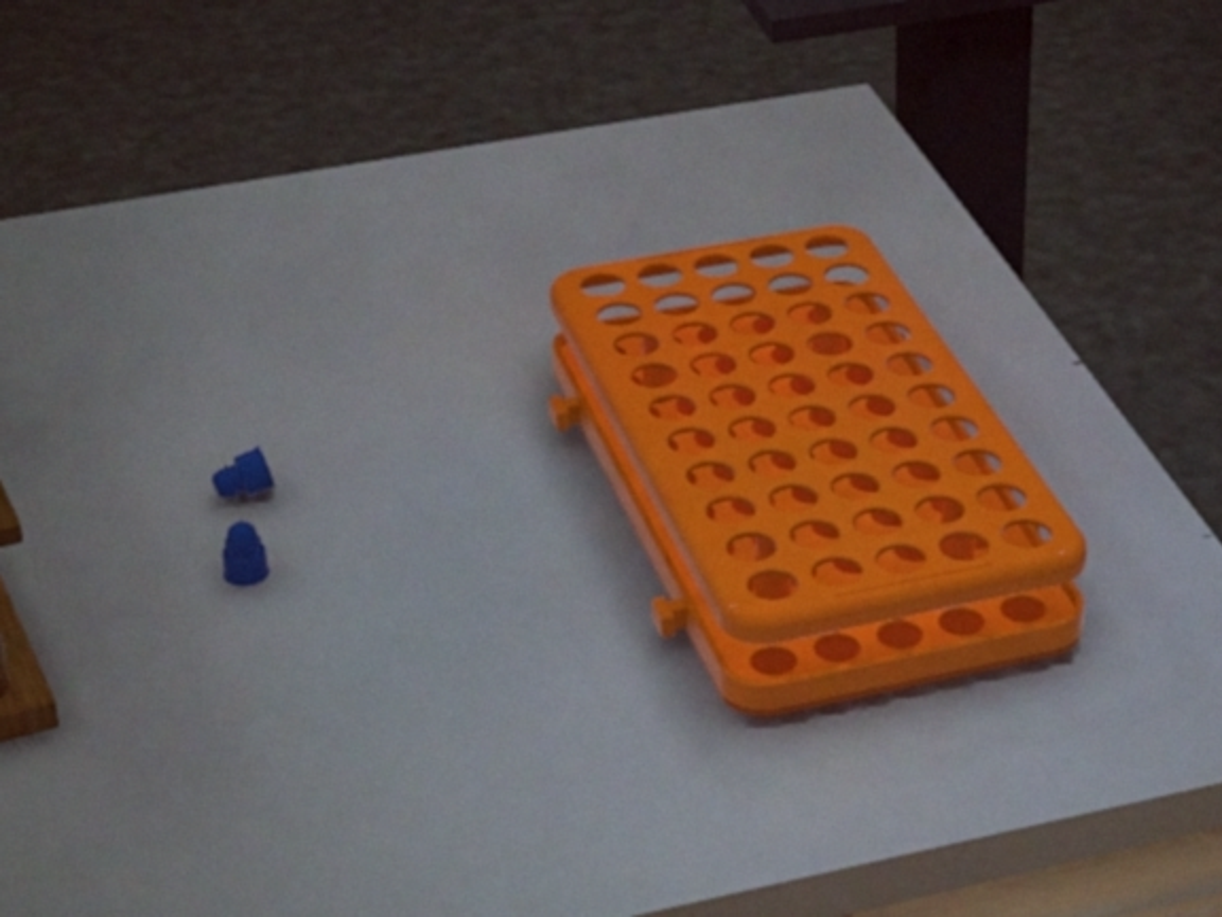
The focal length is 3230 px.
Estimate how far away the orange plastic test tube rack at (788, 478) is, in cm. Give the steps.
True size ≈ 13.3 cm
Edges: (644, 549), (972, 382)
Apparent size = √((972 − 644)² + (549 − 382)²) = 368 px
Depth = focal length × true size ÷ apparent size = 3230 × 13.3 ÷ 368 = 116.7 cm
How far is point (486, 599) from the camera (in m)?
1.118
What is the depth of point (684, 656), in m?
1.091
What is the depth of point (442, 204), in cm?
135.0
